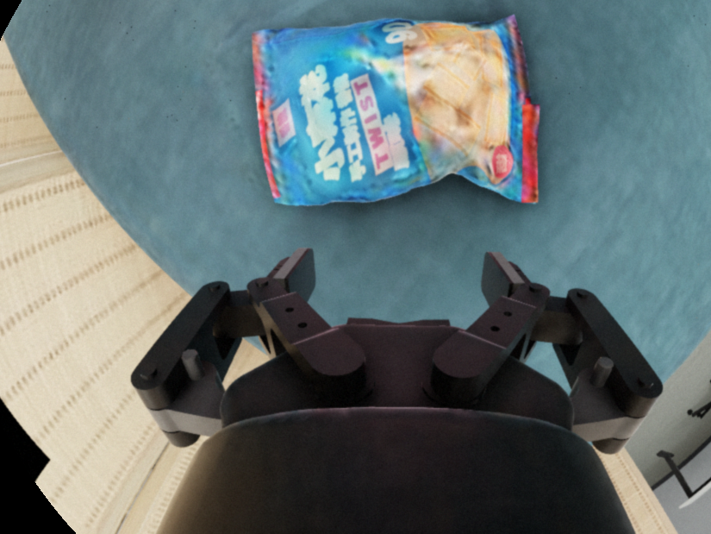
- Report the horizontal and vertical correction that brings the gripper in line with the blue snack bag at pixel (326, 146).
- left 0.039 m, up 0.059 m
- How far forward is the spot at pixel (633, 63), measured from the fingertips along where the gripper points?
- 0.057 m
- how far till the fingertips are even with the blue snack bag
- 0.022 m
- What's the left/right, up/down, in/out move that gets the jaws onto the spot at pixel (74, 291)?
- left 0.405 m, down 0.074 m, forward 0.042 m
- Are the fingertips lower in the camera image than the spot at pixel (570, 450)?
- no
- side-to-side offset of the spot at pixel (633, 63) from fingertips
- right 0.187 m
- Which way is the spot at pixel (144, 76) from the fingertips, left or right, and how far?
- left 0.214 m
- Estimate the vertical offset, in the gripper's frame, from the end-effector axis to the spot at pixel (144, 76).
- up 0.135 m
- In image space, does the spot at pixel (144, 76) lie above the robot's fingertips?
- yes
